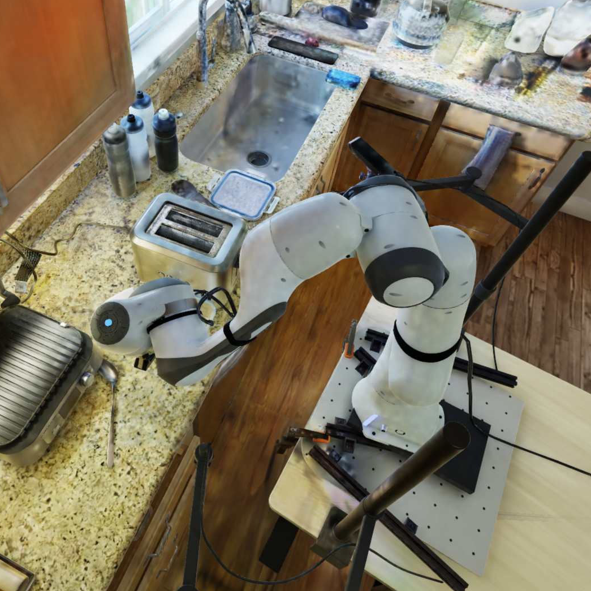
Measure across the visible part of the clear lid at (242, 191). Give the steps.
Real span ≈ 22.7 cm
Edge pixels: (210, 180), (277, 204)
Span in the image = sqrt((277 - 210)^2 + (204 - 180)^2) = 71 px
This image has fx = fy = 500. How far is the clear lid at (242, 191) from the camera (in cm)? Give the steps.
Distance = focal length * real span / span in the image = 500 * 22.7 / 71 = 159.9 cm
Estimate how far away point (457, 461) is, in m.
1.153
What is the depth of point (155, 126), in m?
1.479
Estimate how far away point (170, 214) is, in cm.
130.9
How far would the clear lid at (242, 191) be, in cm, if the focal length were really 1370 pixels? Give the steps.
Distance = focal length * real span / span in the image = 1370 * 22.7 / 71 = 438.0 cm
